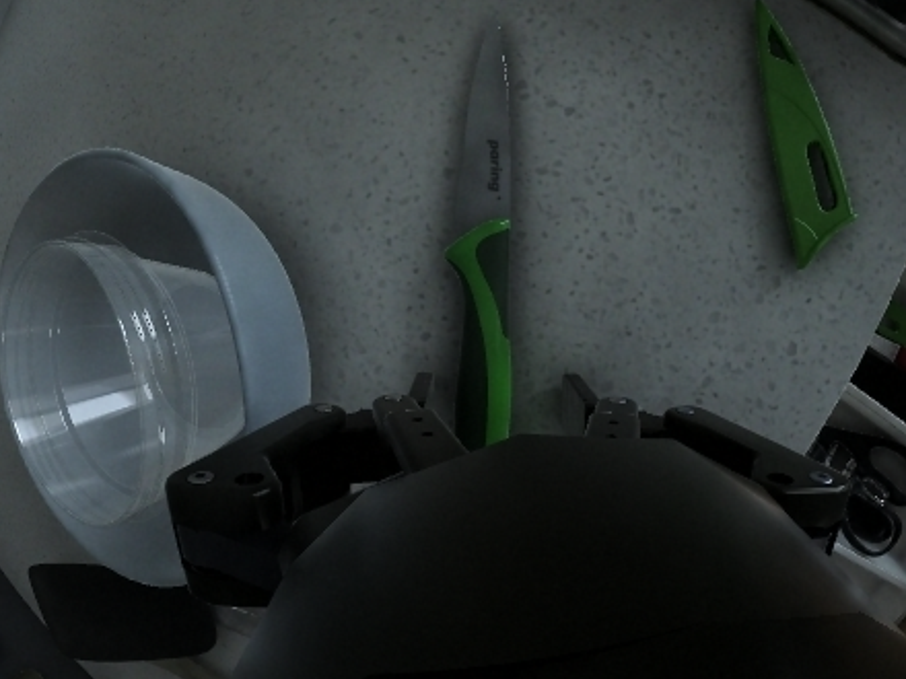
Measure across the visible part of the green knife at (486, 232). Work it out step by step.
Actual size ≈ 2.2 cm
Opposite edges: (451, 232), (510, 232)
Size in the image = 510 - 451 = 59 px
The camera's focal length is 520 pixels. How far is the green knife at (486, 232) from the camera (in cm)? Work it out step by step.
Distance = focal length · actual size / size in the image = 520 · 2.2 / 59 = 19.4 cm
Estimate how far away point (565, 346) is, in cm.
18.5
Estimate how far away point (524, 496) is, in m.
0.039
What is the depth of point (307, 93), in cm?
20.0
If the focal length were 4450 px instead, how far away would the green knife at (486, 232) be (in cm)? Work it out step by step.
Distance = focal length · actual size / size in the image = 4450 · 2.2 / 59 = 165.9 cm
